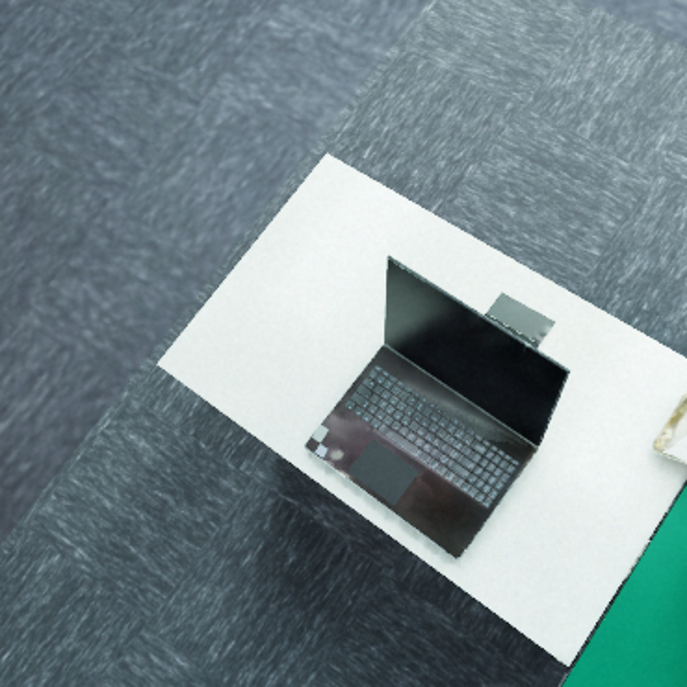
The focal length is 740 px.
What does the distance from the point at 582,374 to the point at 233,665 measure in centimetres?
133.0

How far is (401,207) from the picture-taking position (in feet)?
5.25

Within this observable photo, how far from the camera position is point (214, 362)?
1.57 m

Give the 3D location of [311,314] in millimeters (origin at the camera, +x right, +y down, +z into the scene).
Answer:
(-61, -56, 1558)

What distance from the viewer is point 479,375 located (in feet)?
4.29

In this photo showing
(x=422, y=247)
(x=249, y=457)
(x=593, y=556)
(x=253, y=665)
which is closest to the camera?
(x=593, y=556)

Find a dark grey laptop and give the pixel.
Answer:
(437, 418)

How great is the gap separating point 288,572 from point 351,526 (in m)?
0.22

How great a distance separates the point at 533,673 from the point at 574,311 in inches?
40.87

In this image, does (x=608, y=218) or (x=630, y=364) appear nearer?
(x=630, y=364)

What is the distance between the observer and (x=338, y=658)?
6.559ft

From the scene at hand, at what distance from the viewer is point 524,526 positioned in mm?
1294

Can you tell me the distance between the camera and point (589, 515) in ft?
4.17

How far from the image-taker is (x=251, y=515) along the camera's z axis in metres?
2.21

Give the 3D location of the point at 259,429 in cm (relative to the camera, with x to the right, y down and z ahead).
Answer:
(-16.1, 17.3, 149.2)

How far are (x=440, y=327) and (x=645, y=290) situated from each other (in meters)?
1.15

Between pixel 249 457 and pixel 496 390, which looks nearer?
pixel 496 390

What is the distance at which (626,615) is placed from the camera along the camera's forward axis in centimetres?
119.2
